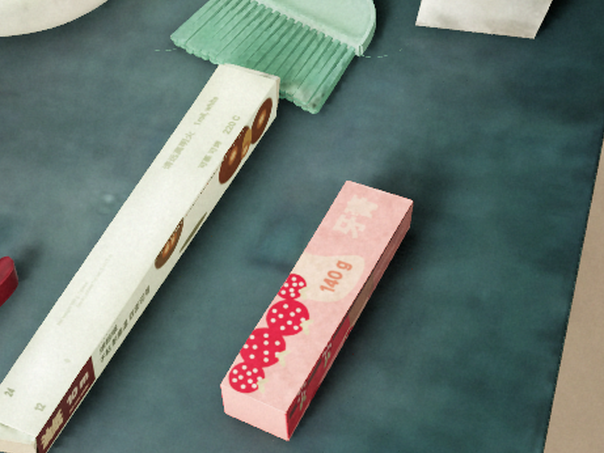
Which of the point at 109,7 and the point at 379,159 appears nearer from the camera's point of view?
the point at 379,159

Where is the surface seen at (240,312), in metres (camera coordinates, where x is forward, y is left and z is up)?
(1.324, 0.040, -0.056)

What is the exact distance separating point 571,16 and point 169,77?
0.294 metres

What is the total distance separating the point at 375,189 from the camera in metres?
1.339

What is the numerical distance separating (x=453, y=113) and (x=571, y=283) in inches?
6.43

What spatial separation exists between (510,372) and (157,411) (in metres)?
0.225

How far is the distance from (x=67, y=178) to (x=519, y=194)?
0.311 meters

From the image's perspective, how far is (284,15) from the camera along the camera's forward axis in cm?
146.5

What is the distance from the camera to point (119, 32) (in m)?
1.475

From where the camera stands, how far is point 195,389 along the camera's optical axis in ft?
4.235

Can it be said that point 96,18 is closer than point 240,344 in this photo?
No

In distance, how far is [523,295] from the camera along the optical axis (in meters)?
1.322

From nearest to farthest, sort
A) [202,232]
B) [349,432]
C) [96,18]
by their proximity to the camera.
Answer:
1. [349,432]
2. [202,232]
3. [96,18]

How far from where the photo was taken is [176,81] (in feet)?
4.738

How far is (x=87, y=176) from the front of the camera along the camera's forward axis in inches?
55.00

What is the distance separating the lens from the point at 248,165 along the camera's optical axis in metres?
1.396

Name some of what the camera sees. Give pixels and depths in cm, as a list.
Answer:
- long pink box (370, 232): 131.8 cm

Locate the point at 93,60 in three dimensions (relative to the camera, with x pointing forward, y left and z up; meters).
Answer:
(1.459, 0.150, 0.120)
